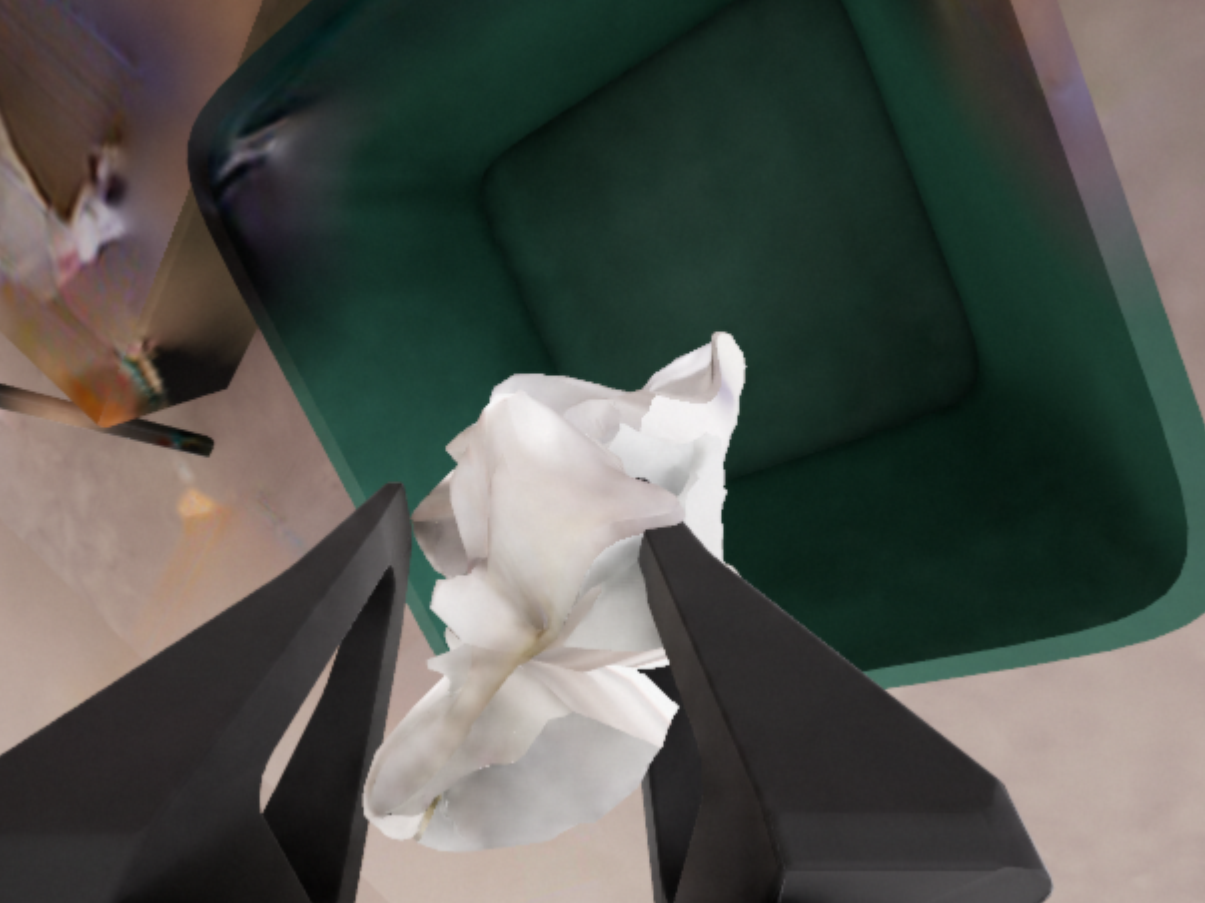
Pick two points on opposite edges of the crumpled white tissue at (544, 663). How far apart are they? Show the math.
Real span ≈ 7.3 cm
Edge pixels: (513, 846), (593, 384)
Span in the image = √((593 − 513)² + (846 − 384)²) = 469 px
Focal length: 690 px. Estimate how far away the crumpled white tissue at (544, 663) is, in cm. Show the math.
Depth = focal length × real span / span in the image = 690 × 7.3 / 469 = 10.7 cm
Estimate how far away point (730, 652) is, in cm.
6.7
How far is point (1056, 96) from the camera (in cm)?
19.9
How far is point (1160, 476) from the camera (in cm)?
22.7
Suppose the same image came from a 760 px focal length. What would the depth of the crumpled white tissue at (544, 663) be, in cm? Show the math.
Depth = focal length × real span / span in the image = 760 × 7.3 / 469 = 11.8 cm
